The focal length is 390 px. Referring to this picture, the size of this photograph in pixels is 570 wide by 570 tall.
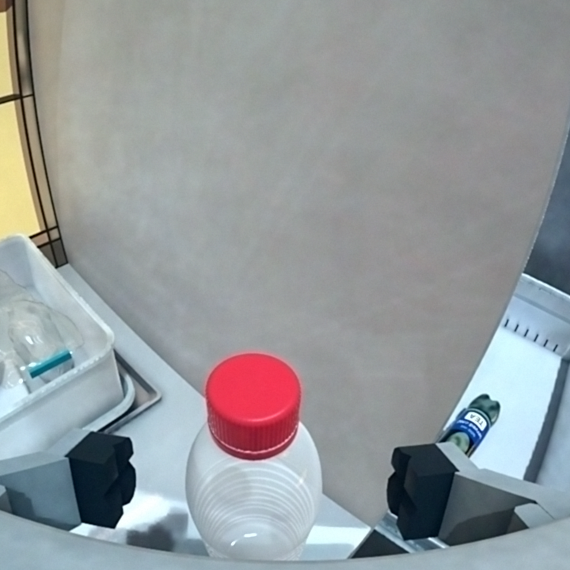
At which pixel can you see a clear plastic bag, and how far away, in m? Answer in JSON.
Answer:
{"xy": [23, 323], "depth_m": 0.321}

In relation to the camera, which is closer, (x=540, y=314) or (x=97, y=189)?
(x=97, y=189)

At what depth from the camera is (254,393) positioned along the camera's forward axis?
114 mm

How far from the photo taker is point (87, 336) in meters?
0.368

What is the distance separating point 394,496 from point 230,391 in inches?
2.27

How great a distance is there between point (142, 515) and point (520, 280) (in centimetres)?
89.9

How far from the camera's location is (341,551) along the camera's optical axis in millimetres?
256

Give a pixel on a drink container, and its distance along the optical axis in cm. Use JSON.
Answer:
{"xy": [473, 431], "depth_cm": 55.8}

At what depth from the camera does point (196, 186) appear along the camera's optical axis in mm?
239

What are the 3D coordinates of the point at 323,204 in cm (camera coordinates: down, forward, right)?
(-3.8, 17.7, 1.8)

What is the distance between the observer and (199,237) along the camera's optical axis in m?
0.261

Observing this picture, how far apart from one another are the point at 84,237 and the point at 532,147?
489mm

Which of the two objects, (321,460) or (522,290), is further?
(522,290)

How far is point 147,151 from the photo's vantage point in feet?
0.862

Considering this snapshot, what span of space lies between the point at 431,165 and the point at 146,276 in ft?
0.953

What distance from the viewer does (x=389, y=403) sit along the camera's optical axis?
0.662 feet

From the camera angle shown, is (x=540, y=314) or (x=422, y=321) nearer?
(x=422, y=321)

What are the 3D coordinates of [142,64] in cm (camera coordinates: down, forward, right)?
(-15.3, 22.5, -9.8)

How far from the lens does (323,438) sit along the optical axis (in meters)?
0.262
